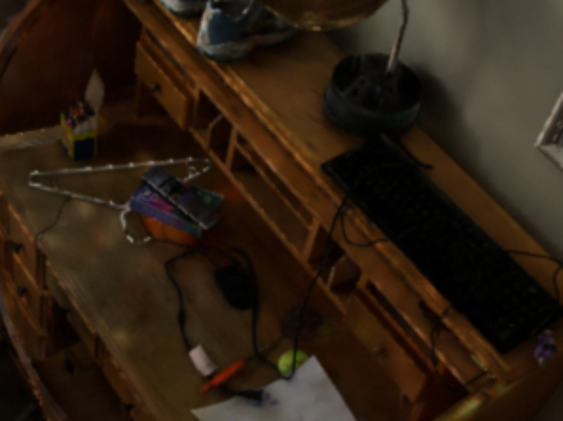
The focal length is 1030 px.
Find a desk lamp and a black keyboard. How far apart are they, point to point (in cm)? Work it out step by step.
Desk lamp: at (381, 86), depth ≈ 175.6 cm
Black keyboard: at (501, 302), depth ≈ 158.3 cm
Offset across the image ≈ 40.2 cm
Depth offset = 175.6 − 158.3 = 17.3 cm
Distance = √(offset across the image² + depth offset²) = √(40.2² + 17.3²) = 43.8 cm
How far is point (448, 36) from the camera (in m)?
1.746
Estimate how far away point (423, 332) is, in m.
1.624
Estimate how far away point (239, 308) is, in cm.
208.7
